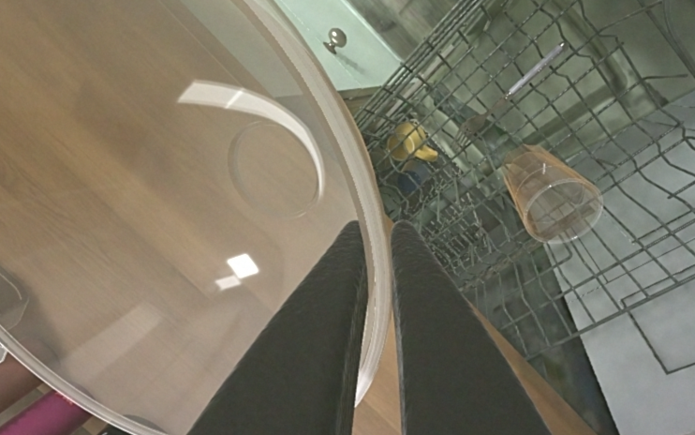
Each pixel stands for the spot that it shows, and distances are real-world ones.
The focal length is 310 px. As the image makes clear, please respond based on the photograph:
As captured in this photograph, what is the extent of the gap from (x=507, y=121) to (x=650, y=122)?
35.5cm

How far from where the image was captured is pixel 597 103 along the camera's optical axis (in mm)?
501

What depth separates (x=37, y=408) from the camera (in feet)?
1.638

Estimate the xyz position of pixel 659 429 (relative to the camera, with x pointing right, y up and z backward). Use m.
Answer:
(0.294, -0.197, -0.245)

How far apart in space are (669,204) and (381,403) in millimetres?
531

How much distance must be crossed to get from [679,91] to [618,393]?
0.498m

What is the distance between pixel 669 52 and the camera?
0.392 metres

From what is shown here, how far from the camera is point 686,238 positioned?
0.340m

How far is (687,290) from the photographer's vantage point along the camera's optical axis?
0.302 meters

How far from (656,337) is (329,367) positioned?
0.462 m

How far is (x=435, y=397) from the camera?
0.107 ft

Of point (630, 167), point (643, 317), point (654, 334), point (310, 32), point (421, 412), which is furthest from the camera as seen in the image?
point (630, 167)

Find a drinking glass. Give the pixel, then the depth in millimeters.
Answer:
(549, 219), 351 millimeters

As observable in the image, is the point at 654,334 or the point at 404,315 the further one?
the point at 654,334

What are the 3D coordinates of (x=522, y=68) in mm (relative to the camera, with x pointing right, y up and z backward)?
(381, 317, -575)

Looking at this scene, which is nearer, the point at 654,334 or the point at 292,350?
the point at 292,350

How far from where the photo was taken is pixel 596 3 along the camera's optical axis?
0.420 metres

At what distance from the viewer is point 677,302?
30.3 centimetres

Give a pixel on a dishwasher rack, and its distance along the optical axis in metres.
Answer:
[471, 180], 0.449 metres
